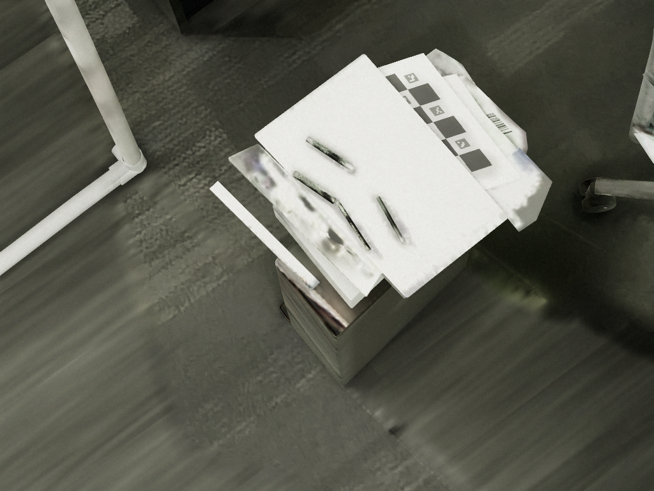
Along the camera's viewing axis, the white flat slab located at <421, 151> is 2.07 meters out.
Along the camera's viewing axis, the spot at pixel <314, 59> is 2.80 meters out.
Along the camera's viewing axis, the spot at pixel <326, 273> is 2.09 meters out.
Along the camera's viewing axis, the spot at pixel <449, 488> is 2.59 meters out.
